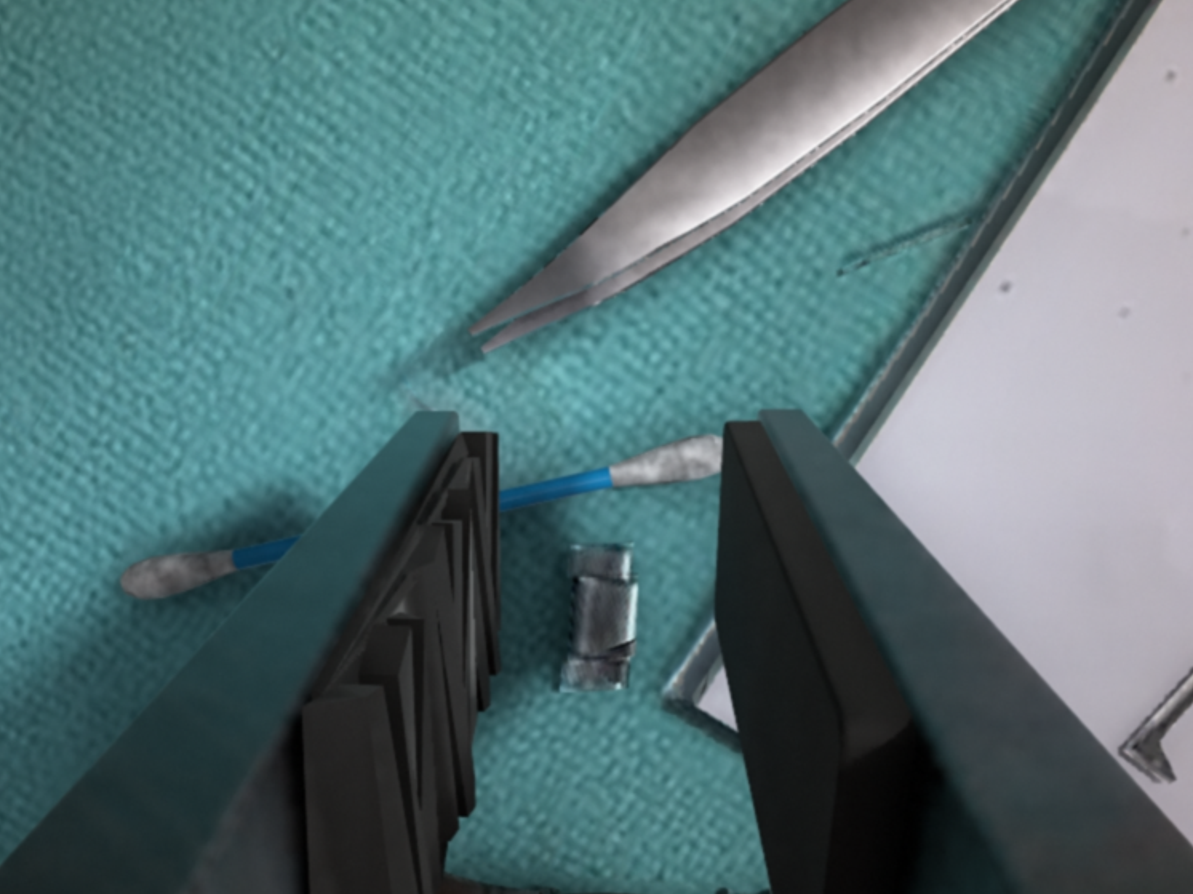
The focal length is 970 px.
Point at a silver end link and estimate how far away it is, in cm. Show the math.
Pixel: (600, 563)
Opposite edges: (596, 690), (605, 542)
Size in the image = sqrt((605 - 596)^2 + (690 - 542)^2) = 148 px
Physical size: about 1.8 cm
Depth = focal length * physical size / size in the image = 970 * 1.8 / 148 = 11.8 cm
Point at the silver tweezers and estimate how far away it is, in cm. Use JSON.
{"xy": [886, 23], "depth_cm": 10.2}
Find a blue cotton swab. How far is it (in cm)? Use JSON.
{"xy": [701, 453], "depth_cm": 11.2}
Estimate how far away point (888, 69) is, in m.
0.102
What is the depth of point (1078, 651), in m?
0.111
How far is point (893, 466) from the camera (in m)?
0.109
